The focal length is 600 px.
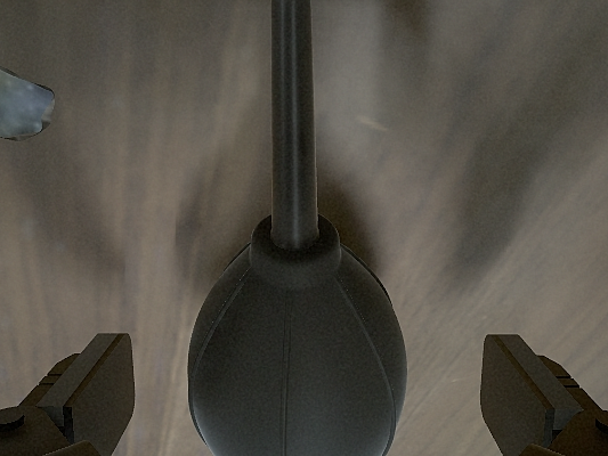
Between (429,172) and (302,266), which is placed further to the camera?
(429,172)

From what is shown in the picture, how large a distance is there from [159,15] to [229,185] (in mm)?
42

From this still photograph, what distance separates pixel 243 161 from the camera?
13.2 cm

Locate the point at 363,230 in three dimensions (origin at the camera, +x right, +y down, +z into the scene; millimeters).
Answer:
(15, 1, 147)

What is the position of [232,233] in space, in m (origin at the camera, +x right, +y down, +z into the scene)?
(-0.018, 0.001, 0.148)

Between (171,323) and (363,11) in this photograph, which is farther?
(171,323)

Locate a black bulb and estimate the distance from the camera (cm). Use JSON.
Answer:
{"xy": [283, 303], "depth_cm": 11.4}

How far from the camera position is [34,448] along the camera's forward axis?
0.305 ft

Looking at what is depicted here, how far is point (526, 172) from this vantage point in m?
0.14

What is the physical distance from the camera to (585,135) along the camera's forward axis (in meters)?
0.13

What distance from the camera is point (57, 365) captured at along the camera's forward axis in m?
0.13

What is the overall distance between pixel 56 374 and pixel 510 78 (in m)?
0.11

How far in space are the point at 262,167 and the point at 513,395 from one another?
7.2 cm

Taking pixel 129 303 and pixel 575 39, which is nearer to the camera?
pixel 575 39

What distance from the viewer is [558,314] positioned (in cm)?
17.1

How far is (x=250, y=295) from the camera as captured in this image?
0.382 ft

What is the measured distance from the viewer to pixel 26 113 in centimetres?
12.3

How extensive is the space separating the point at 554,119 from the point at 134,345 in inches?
5.19
